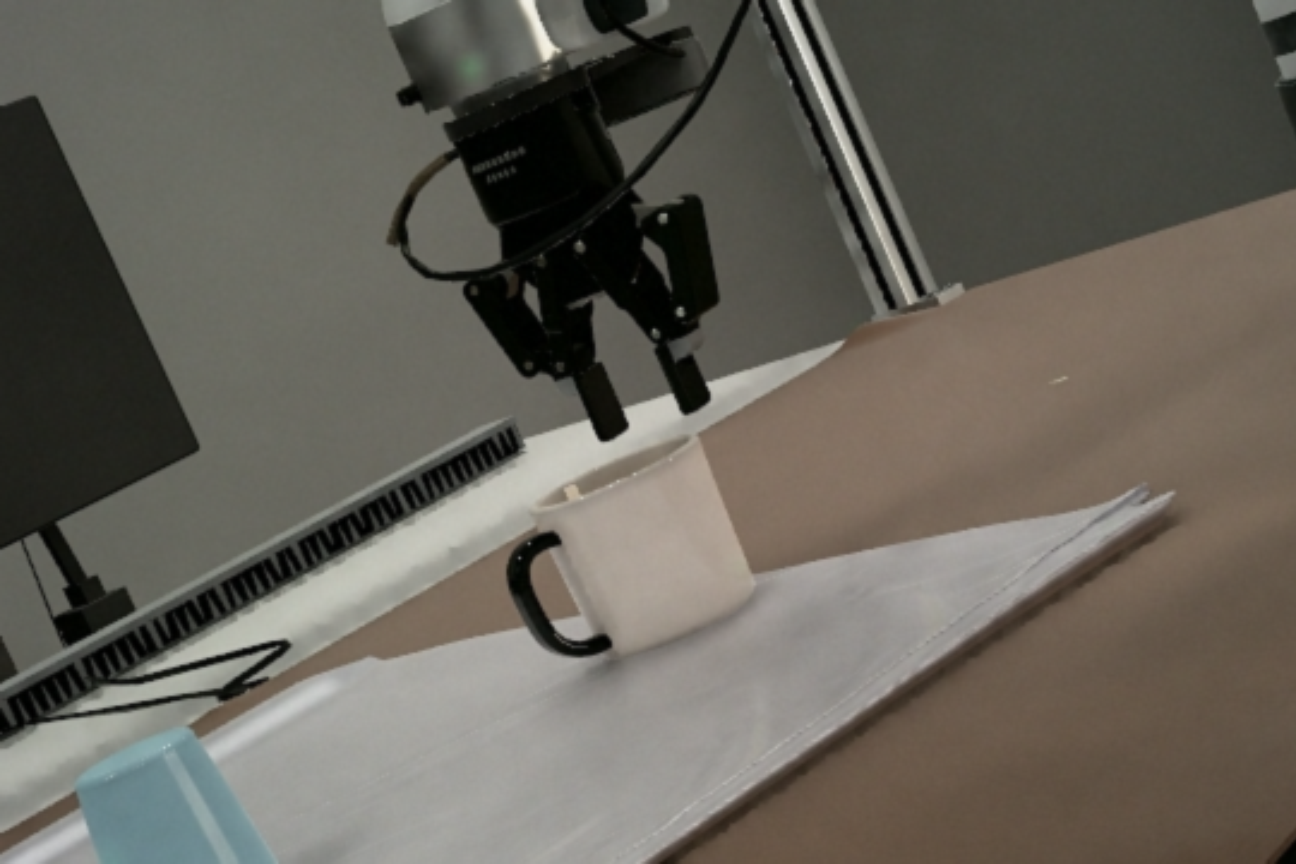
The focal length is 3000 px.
In this image, the depth of the white mug is roughly 1.51 metres.
The span of the white mug from edge to edge is 0.12 metres.
